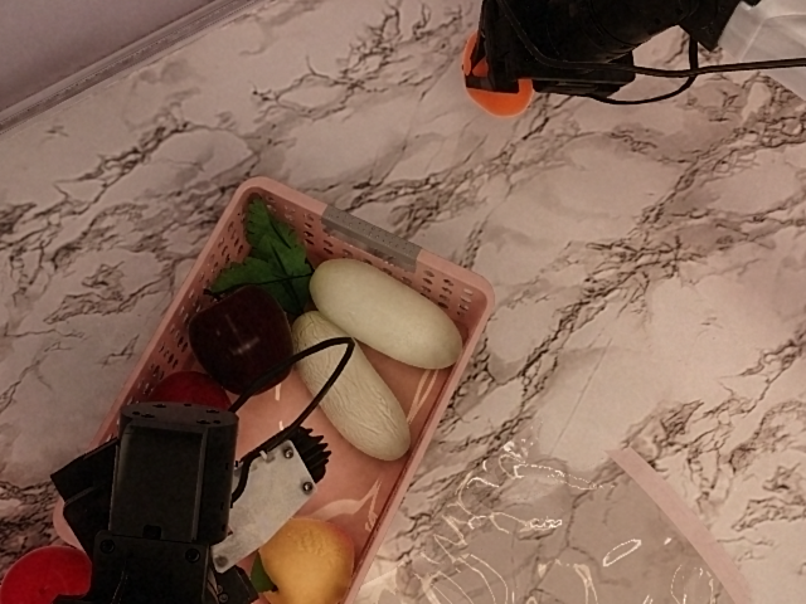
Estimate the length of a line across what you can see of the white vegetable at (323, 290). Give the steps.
Actual span: about 17.9 cm
Edges: (243, 261), (462, 340)
Span in pixels = sqrt((462 - 243)^2 + (340 - 261)^2) = 233 px
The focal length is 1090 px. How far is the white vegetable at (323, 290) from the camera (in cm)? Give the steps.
Depth = focal length * actual span / span in pixels = 1090 * 17.9 / 233 = 83.7 cm
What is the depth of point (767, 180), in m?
0.930
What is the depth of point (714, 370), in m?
0.879
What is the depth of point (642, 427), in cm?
86.2
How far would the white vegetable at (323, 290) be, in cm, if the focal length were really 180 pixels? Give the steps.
Depth = focal length * actual span / span in pixels = 180 * 17.9 / 233 = 13.8 cm
